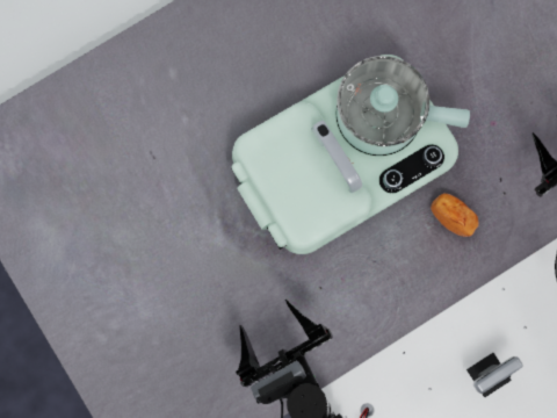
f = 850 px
- Let me know the depth of the orange brown food at x=456, y=223. Round it. Don't use digits.
- One hundred fifty-five centimetres
- Let me know the depth of the small green pot at x=456, y=114. Round it. Don't use digits.
- One hundred fifty centimetres
- Let me know the depth of the green breakfast machine at x=319, y=174. Round it. Don't use digits.
- One hundred fifty-three centimetres
- Let me know the depth of the point at x=34, y=179. Round it. Don't use digits.
- One hundred sixty-three centimetres
- Let me know the depth of the clear lid at x=368, y=112. Round it. Don't use digits.
- One hundred forty-seven centimetres
- Let me know the depth of the point at x=287, y=76. Round it. Don't use digits.
- One hundred sixty-five centimetres
- Does the gap between the lens and the point at x=353, y=409 exceed 280 centimetres?
- No
- How distant is the small green pot at x=456, y=114 from the clear lid at x=368, y=112? Round it. Don't use digits.
- Sixteen centimetres
